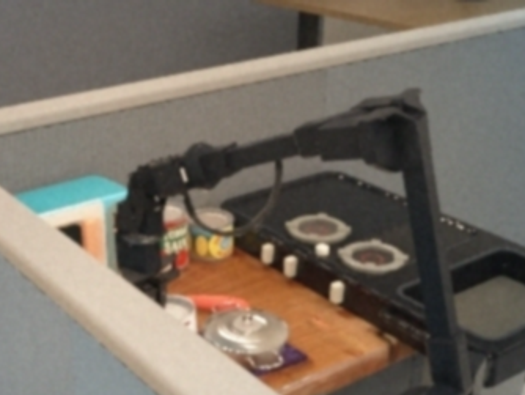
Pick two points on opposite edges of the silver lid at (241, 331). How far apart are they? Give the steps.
Real size ≈ 9.3 cm
Endpoints: (207, 331), (287, 331)
Size in pixels = 287 - 207 = 80 px
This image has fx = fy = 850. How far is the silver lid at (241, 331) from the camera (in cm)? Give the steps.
Distance from the camera = focal length · real size / size in pixels = 850 · 9.3 / 80 = 98.8 cm
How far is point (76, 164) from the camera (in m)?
1.20
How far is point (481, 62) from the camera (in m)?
1.64
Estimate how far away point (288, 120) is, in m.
1.41
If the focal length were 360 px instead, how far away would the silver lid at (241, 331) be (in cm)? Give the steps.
Distance from the camera = focal length · real size / size in pixels = 360 · 9.3 / 80 = 41.9 cm
